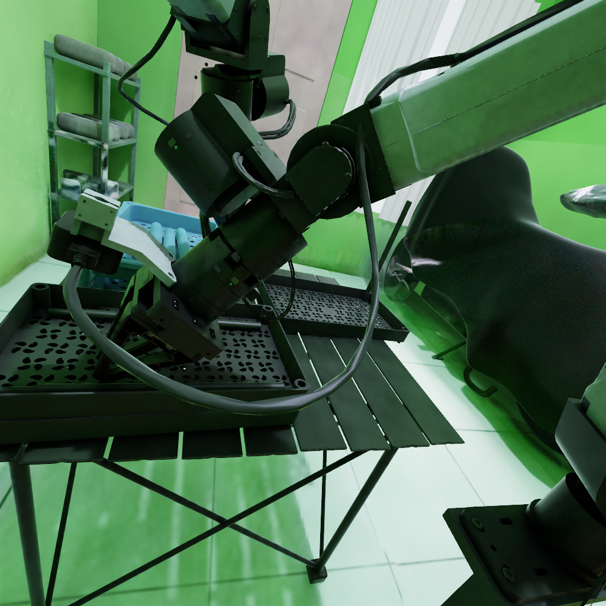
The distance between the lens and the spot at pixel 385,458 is 51.4 cm.
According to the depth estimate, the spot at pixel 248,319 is 46.2 cm from the camera.
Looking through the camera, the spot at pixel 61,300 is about 36.8 cm away.
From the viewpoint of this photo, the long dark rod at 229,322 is 42.0 cm away.
